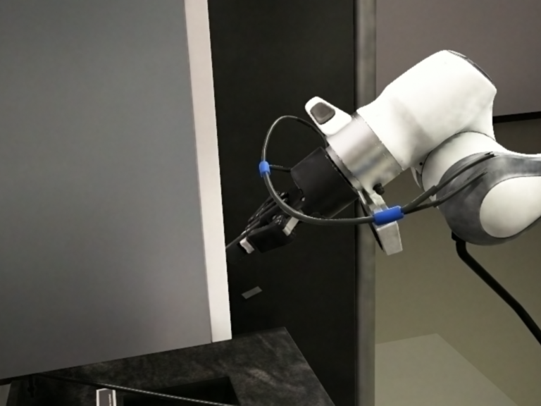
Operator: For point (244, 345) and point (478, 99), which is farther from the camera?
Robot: Point (244, 345) lies farther out.
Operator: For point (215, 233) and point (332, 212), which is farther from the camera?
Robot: Point (332, 212) lies farther out.
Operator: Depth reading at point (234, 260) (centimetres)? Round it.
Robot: 75 cm.
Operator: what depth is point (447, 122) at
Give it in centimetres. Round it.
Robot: Somewhere near 67 cm.
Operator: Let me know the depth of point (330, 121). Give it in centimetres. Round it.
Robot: Its depth is about 71 cm.
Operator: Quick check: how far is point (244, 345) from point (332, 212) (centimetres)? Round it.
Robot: Straight line: 83 cm.
